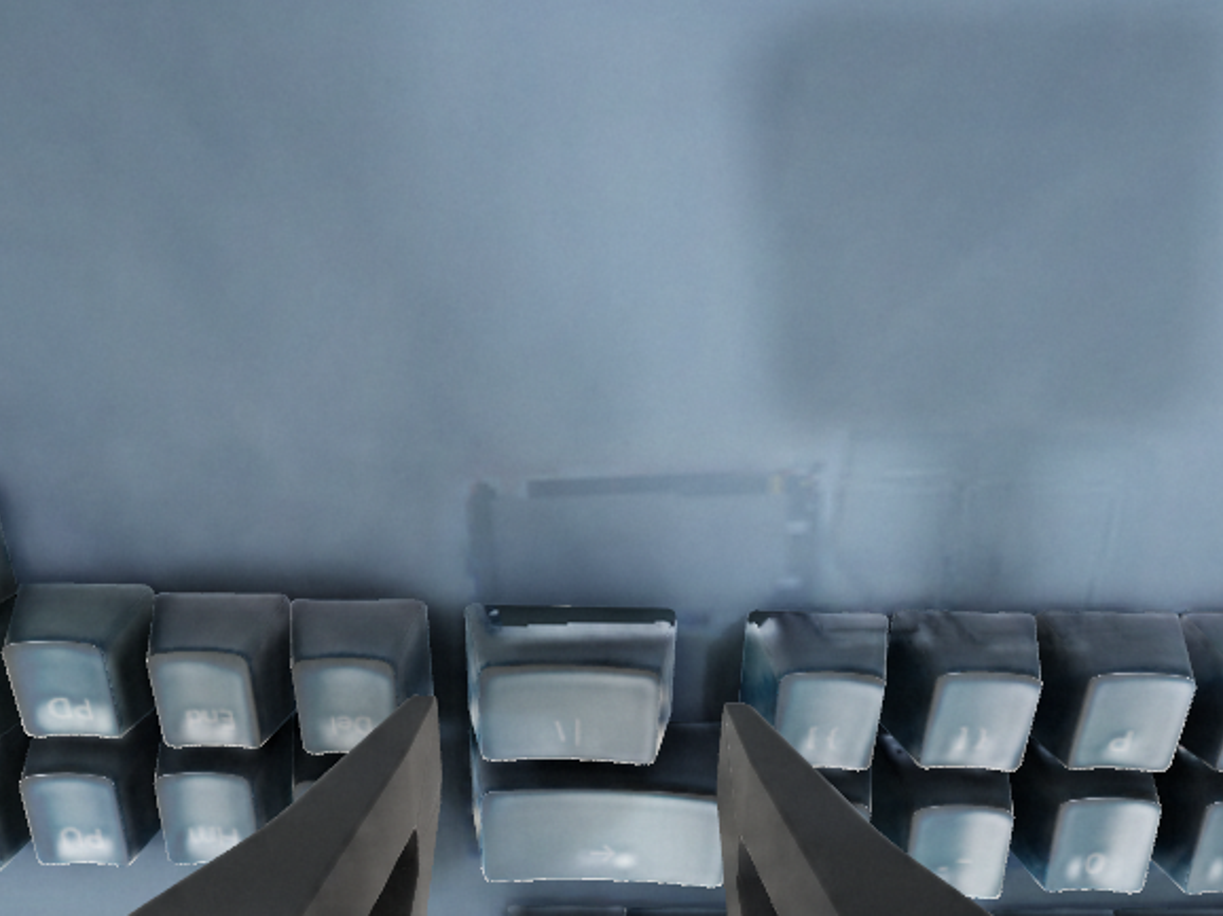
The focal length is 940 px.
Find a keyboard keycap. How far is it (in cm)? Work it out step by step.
Pixel: (517, 711)
Endpoints: (467, 682), (672, 686)
Apparent size = √((672 − 467)² + (686 − 682)²) = 205 px
Physical size ≈ 2.7 cm
Distance = focal length × physical size ÷ apparent size = 940 × 2.7 ÷ 205 = 12.4 cm
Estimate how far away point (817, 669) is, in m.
0.115
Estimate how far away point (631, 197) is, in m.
0.103
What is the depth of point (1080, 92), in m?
0.097
